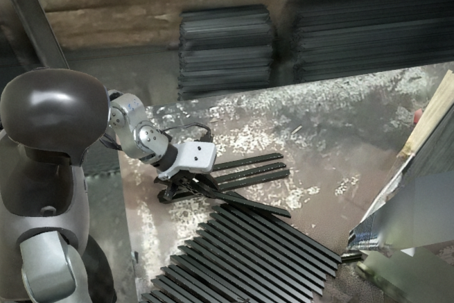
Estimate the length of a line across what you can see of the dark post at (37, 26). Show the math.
Real size ≈ 6.3 cm
Edges: (26, 32), (49, 21)
Apparent size = √((49 - 26)² + (32 - 21)²) = 25 px
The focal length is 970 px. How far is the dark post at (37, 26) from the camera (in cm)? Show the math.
Distance = focal length × real size / apparent size = 970 × 6.3 / 25 = 244.4 cm
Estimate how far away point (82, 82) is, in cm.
125.7
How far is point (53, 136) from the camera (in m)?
1.237
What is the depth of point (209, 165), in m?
1.590
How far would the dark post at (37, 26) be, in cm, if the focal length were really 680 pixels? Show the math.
Distance = focal length × real size / apparent size = 680 × 6.3 / 25 = 171.4 cm
